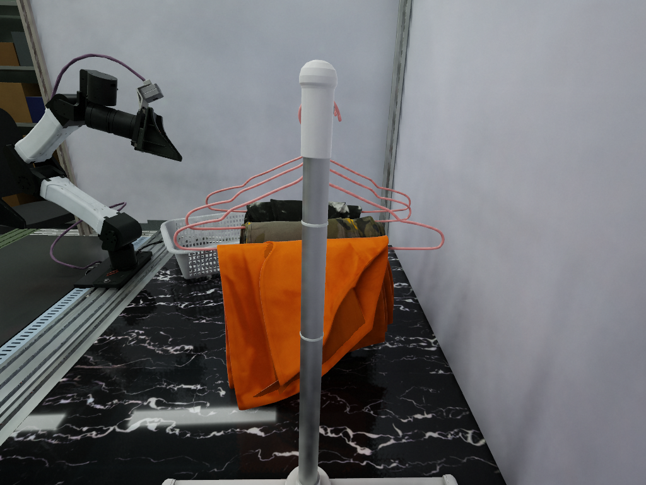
Compute the depth of the point at 506,260 in camera coordinates.
(A) 78.1 cm
(B) 46.9 cm
(C) 216.1 cm
(D) 129.9 cm
Answer:
B
The pink hanger at 183,247: more than 40 cm from the lens or not?
(A) No
(B) Yes
Answer:
B
Checking: how far is the point at 340,6 from my camera right now?
(A) 197.8 cm
(B) 97.8 cm
Answer:
B
What depth does the camera see the point at 157,57 at?
(A) 101.2 cm
(B) 150.1 cm
(C) 330.4 cm
(D) 222.7 cm
Answer:
A
how far away is the point at 491,340 from the camera in this shot
(A) 153.9 cm
(B) 29.0 cm
(C) 88.2 cm
(D) 50.6 cm
Answer:
D
